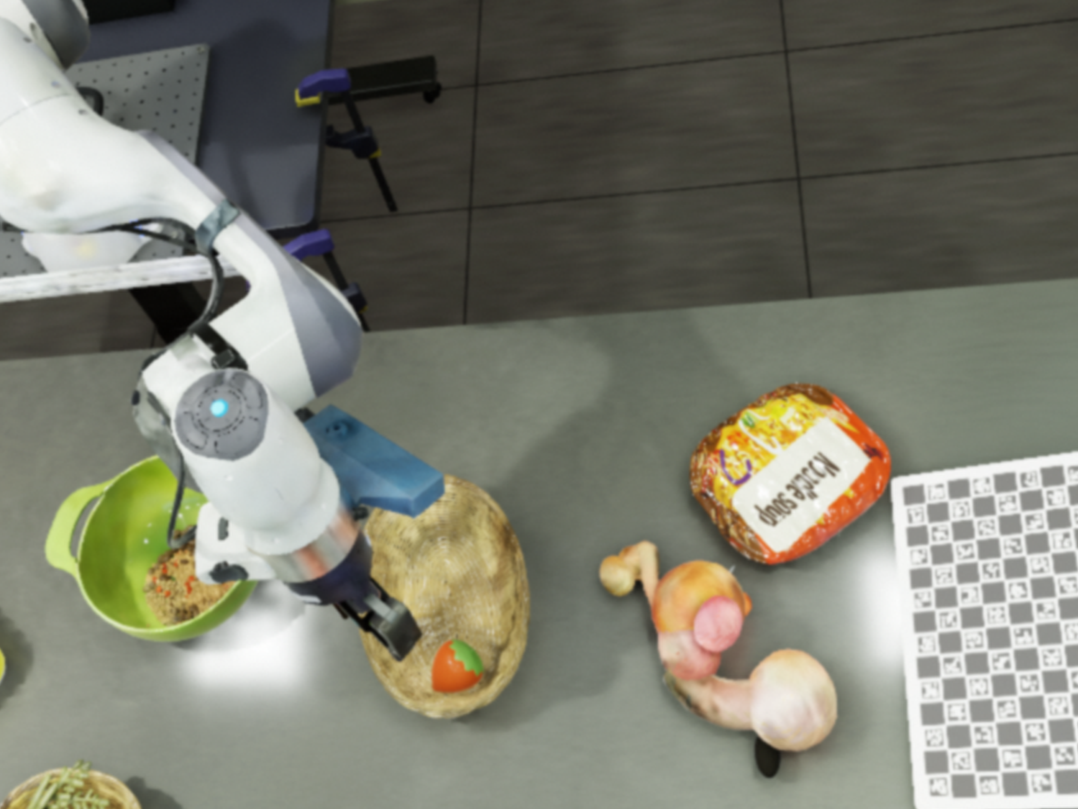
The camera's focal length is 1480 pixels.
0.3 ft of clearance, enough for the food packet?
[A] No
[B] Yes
A
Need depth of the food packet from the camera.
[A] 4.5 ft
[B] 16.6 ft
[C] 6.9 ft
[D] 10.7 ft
A
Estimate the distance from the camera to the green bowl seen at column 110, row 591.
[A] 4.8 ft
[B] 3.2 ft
A
